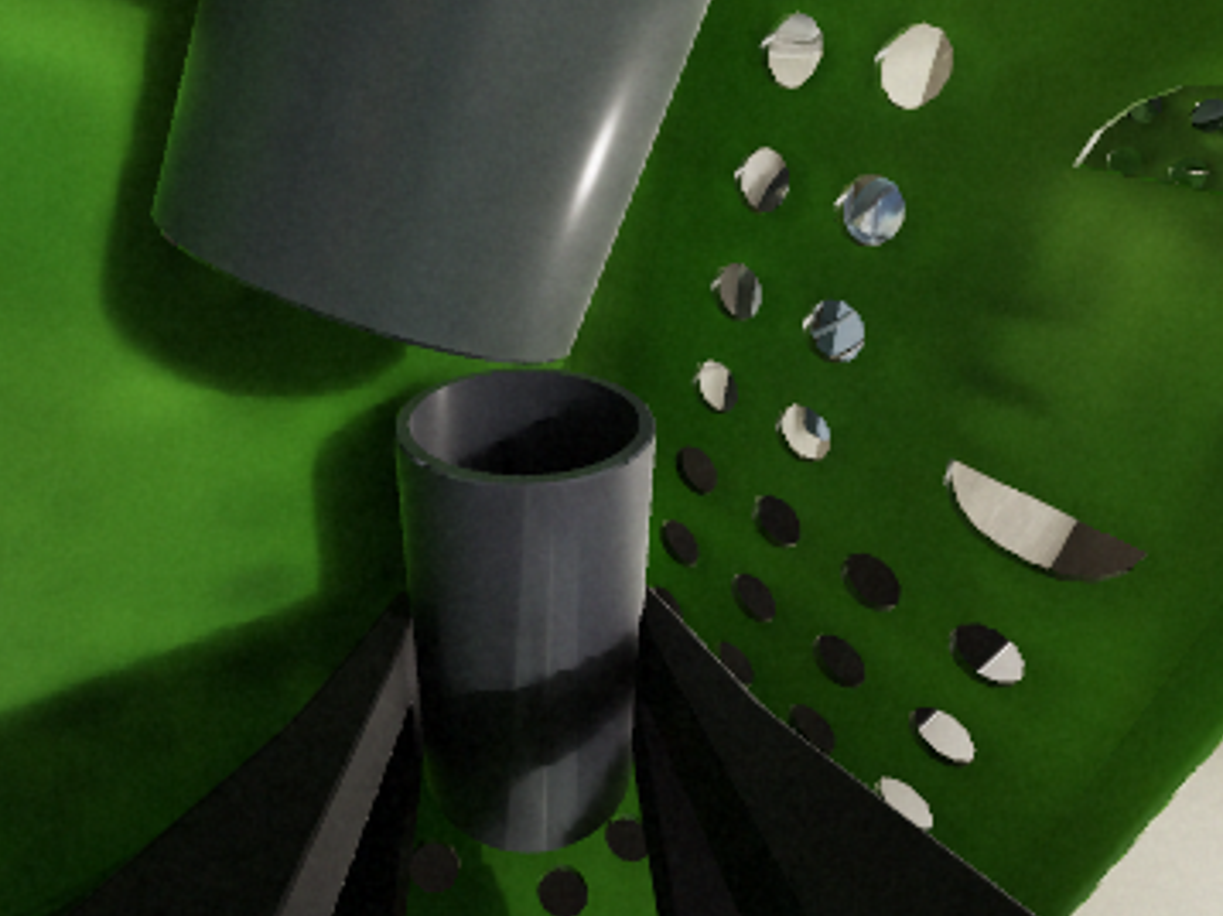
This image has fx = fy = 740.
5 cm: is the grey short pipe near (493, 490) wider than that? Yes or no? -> no
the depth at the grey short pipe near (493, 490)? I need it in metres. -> about 0.074 m
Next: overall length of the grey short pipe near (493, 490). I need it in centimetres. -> about 6.2 cm
